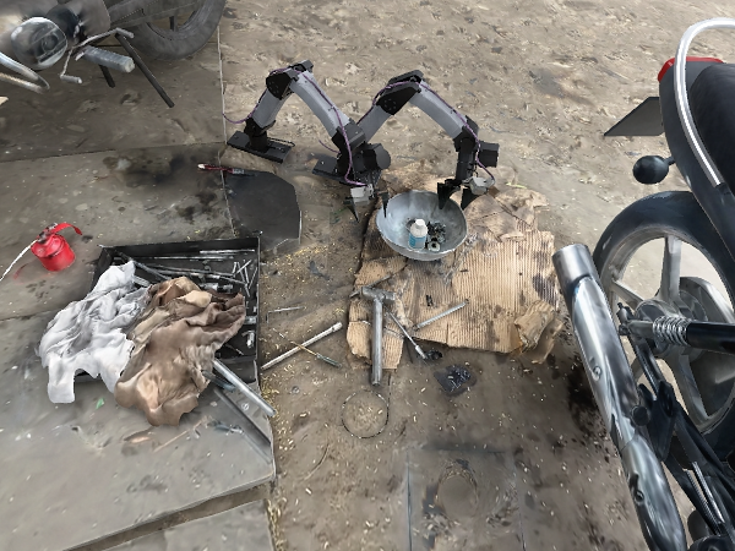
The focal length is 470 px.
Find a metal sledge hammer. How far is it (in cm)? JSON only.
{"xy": [381, 295], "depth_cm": 138.8}
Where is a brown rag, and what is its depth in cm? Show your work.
Position in the image: (175, 350)
Edges: (143, 410), (205, 289)
Apparent span = √((205 − 143)² + (410 − 289)²) = 136 px
Physical span ≈ 30.5 cm
Depth = focal length × physical span ÷ apparent span = 470 × 30.5 ÷ 136 = 105.4 cm
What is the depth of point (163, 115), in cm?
166.1
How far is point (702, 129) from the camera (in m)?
0.801
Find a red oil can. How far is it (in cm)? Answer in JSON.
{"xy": [55, 245], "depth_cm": 122.0}
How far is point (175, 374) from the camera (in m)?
1.092
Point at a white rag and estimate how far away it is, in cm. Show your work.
Position in the image: (85, 338)
Edges: (57, 402), (127, 262)
Apparent span = √((127 − 57)² + (402 − 262)²) = 157 px
Physical span ≈ 37.3 cm
Depth = focal length × physical span ÷ apparent span = 470 × 37.3 ÷ 157 = 111.7 cm
